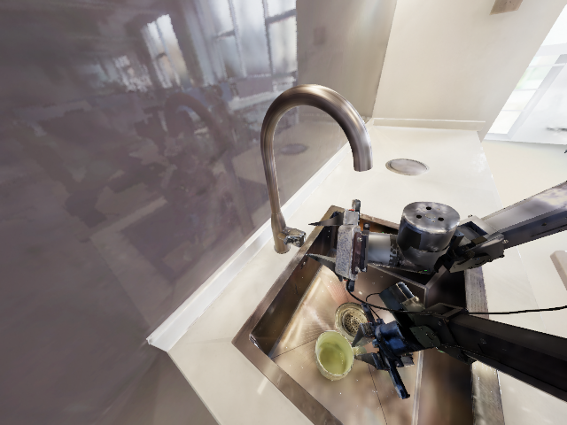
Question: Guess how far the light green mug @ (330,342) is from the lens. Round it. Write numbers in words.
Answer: Forty-nine centimetres

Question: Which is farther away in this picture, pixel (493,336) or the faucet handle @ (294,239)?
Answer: The faucet handle @ (294,239)

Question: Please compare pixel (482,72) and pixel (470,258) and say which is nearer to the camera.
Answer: Pixel (470,258)

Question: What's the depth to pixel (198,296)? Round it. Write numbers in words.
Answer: Thirty-seven centimetres

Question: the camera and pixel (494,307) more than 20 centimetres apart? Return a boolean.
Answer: True

